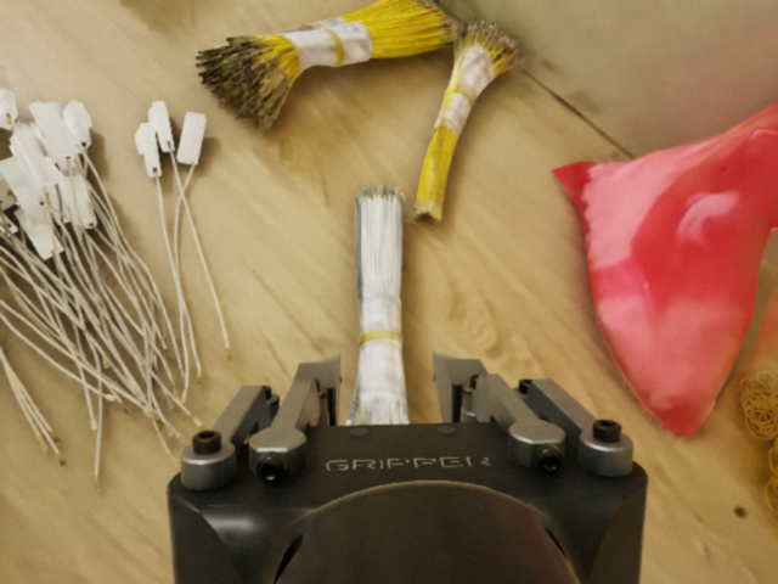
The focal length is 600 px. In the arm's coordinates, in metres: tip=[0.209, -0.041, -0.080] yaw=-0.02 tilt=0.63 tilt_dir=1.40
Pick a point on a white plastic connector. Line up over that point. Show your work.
White plastic connector: pixel (57, 123)
Where the gripper would land: (381, 367)
Offset right in the picture ~ -0.141 m
Offset up in the picture ~ 0.109 m
Picture right, in the arm's axes = (cos(yaw), sin(yaw)) = (cos(-0.02), sin(-0.02)) = (1.000, -0.020)
Picture up, in the arm's axes = (-sin(yaw), cos(yaw)) = (0.020, 1.000)
Move = offset right * picture right + offset up * picture up = -0.141 * (1.000, -0.020) + 0.109 * (0.020, 1.000) = (-0.139, 0.112) m
Target = tip + move = (0.209, -0.041) + (-0.139, 0.112) = (0.070, 0.071) m
Length of the move = sqrt((-0.139)**2 + 0.112**2) = 0.179 m
Lined up before moving (within 0.02 m)? 0.179 >= 0.02, so no
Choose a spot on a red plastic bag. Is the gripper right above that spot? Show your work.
Red plastic bag: pixel (653, 236)
Where the gripper would land: (381, 367)
Offset right in the picture ~ 0.121 m
Offset up in the picture ~ 0.055 m
Picture right, in the arm's axes = (cos(yaw), sin(yaw)) = (cos(-0.02), sin(-0.02)) = (1.000, -0.020)
Picture up, in the arm's axes = (-sin(yaw), cos(yaw)) = (0.020, 1.000)
Move = offset right * picture right + offset up * picture up = 0.121 * (1.000, -0.020) + 0.055 * (0.020, 1.000) = (0.122, 0.053) m
Target = tip + move = (0.209, -0.041) + (0.122, 0.053) = (0.331, 0.012) m
Length of the move = sqrt(0.122**2 + 0.053**2) = 0.133 m
Lined up (within 0.02 m)? 0.133 >= 0.02, so no
